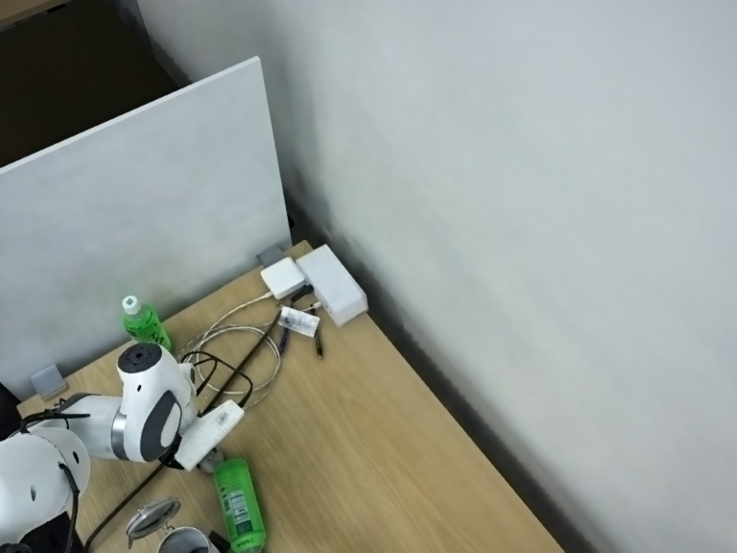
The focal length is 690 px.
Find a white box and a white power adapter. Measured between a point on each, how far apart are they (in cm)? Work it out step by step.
White box: pixel (326, 275), depth ≈ 158.7 cm
White power adapter: pixel (281, 282), depth ≈ 160.1 cm
Offset across the image ≈ 10.6 cm
Depth offset = 160.1 − 158.7 = 1.4 cm
Distance = √(offset across the image² + depth offset²) = √(10.6² + 1.4²) = 10.7 cm
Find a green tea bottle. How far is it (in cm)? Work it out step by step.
Location: (241, 520)
Edges: (222, 511), (256, 503)
Size in the image = √((256 − 222)² + (511 − 503)²) = 35 px
Actual size ≈ 6.4 cm
Depth = focal length × actual size / size in the image = 690 × 6.4 / 35 = 126.2 cm
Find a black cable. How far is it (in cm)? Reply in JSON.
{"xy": [117, 509], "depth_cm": 132.5}
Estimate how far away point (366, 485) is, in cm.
137.8
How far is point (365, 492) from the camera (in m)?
1.370
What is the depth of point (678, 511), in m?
1.097
